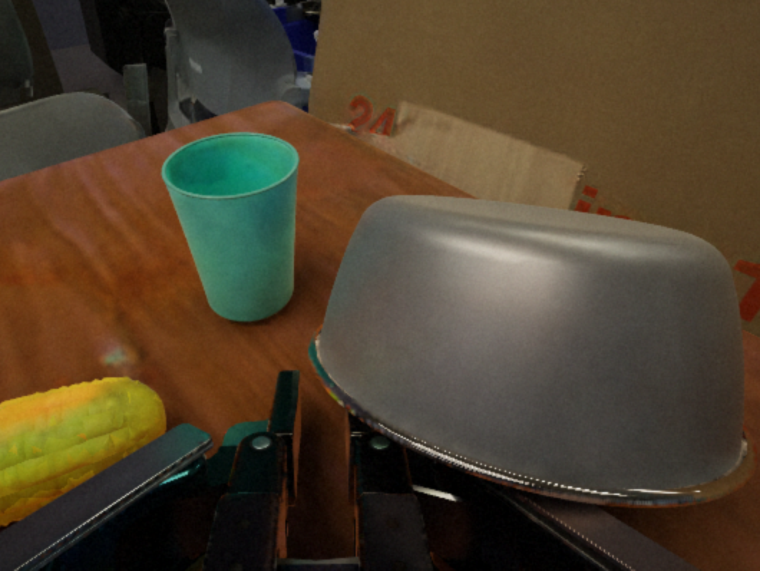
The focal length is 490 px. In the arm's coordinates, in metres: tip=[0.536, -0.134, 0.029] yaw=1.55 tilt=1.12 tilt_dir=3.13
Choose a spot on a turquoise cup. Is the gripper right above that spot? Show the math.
Turquoise cup: pixel (218, 220)
Where the gripper would land: (323, 418)
Gap right in the picture ≈ -0.034 m
Gap up in the picture ≈ 0.038 m
Picture right, in the arm's axes = (cos(yaw), sin(yaw)) = (cos(1.55), sin(1.55)) = (0.021, 1.000)
Picture up, in the arm's axes = (-sin(yaw), cos(yaw)) = (-1.000, 0.021)
Move = gap right × picture right + gap up × picture up = -0.034 × (0.021, 1.000) + 0.038 × (-1.000, 0.021) = (-0.039, -0.033) m
Goal = tip + move = (0.536, -0.134) + (-0.039, -0.033) = (0.497, -0.167) m
Length of the move = √((-0.039)² + (-0.033)²) = 0.051 m
Lined up (within 0.02 m)? 0.051 ≥ 0.02, so no
